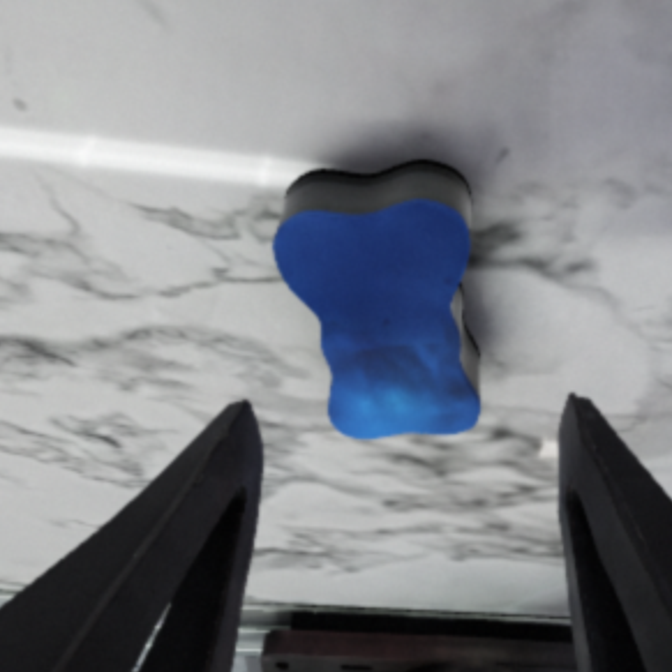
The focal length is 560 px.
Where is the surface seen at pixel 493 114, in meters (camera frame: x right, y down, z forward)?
(0.030, -0.043, 0.101)

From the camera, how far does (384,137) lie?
108mm

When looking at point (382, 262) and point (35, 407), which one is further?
point (35, 407)

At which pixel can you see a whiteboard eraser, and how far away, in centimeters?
[396, 349], 12.3 centimeters

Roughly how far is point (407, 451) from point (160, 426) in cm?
7.6

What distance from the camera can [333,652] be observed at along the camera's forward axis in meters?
0.275

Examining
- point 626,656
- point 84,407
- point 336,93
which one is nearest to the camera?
point 626,656

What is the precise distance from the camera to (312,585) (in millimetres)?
263

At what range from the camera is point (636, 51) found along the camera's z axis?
0.293 ft

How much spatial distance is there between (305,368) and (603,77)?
0.338ft

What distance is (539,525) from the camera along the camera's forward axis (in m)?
0.209

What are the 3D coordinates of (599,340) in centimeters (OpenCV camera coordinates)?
(7.0, 0.1, 13.9)

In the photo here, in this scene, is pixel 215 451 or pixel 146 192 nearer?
pixel 215 451

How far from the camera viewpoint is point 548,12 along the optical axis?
0.287 feet

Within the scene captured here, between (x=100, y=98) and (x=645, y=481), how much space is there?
115 mm

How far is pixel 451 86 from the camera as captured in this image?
0.325ft

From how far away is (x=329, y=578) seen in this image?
10.09 inches

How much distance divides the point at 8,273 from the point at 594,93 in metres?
0.137
